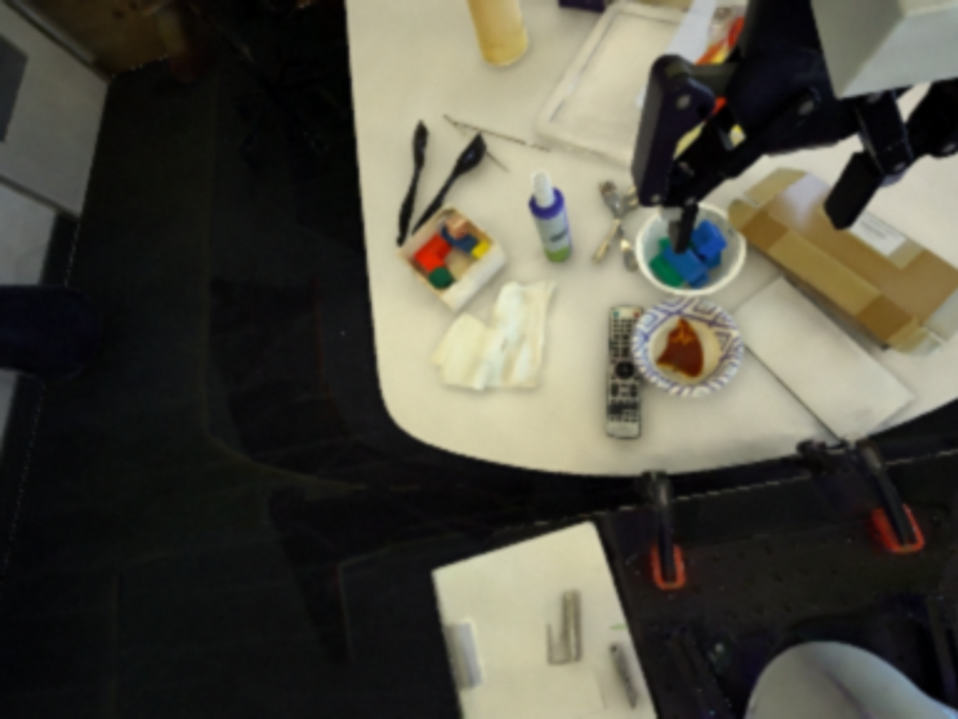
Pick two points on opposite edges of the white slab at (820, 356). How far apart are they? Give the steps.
Real size ≈ 11.7 cm
Edges: (788, 389), (845, 332)
Size in the image = √((845 - 788)² + (389 - 332)²) = 81 px
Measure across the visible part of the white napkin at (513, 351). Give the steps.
Real size ≈ 17.4 cm
Edges: (507, 386), (525, 287)
Size in the image = √((525 - 507)² + (386 - 287)²) = 101 px
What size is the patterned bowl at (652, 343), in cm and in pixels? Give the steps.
Real size ≈ 15.2 cm
Edges: (648, 308), (724, 384)
Size in the image = √((724 - 648)² + (384 - 308)²) = 107 px
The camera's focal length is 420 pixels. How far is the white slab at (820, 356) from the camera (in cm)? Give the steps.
Distance from the camera = focal length · real size / size in the image = 420 · 11.7 / 81 = 60.7 cm
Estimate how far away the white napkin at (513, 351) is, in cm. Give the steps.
Distance from the camera = focal length · real size / size in the image = 420 · 17.4 / 101 = 72.4 cm
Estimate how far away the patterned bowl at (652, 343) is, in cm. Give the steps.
Distance from the camera = focal length · real size / size in the image = 420 · 15.2 / 107 = 59.7 cm
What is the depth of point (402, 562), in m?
1.37
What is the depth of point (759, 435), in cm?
59.4
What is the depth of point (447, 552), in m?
1.35
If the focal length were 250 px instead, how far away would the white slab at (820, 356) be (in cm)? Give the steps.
Distance from the camera = focal length · real size / size in the image = 250 · 11.7 / 81 = 36.1 cm
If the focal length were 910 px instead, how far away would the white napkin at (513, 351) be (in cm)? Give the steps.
Distance from the camera = focal length · real size / size in the image = 910 · 17.4 / 101 = 156.8 cm
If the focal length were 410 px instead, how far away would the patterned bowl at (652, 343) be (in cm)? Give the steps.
Distance from the camera = focal length · real size / size in the image = 410 · 15.2 / 107 = 58.2 cm
